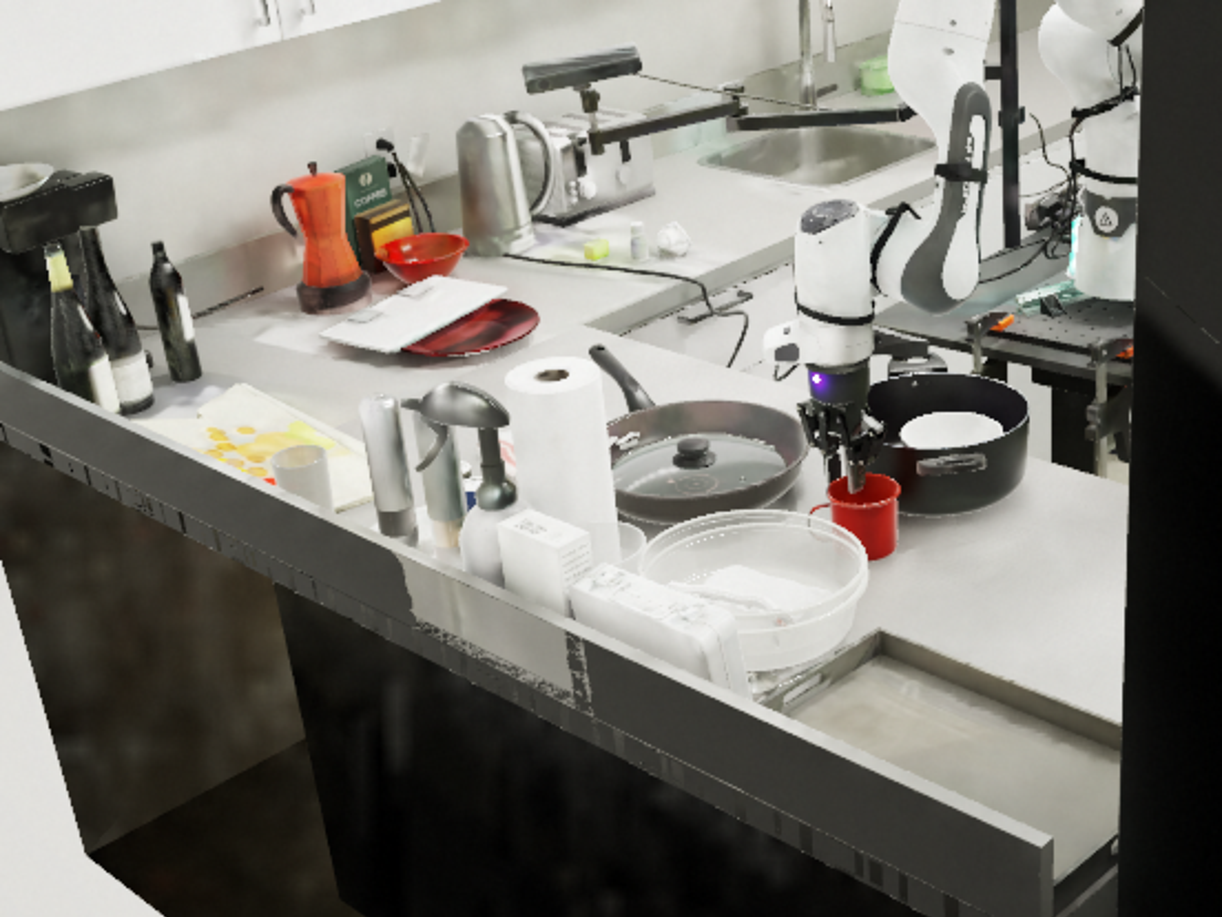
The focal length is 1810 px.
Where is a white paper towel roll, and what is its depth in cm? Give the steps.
Pixel: (547, 444)
Edge pixels: (513, 449), (608, 438)
Span in pixels = sqrt((608 - 513)^2 + (449 - 438)^2) = 96 px
True span ≈ 10.9 cm
Distance from the camera = focal length * true span / span in pixels = 1810 * 10.9 / 96 = 205.5 cm
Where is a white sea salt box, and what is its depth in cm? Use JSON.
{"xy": [532, 543], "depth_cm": 194.7}
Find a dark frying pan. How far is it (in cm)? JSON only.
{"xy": [698, 413], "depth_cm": 253.9}
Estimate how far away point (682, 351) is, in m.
3.238
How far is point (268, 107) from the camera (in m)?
3.188
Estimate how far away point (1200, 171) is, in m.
1.172
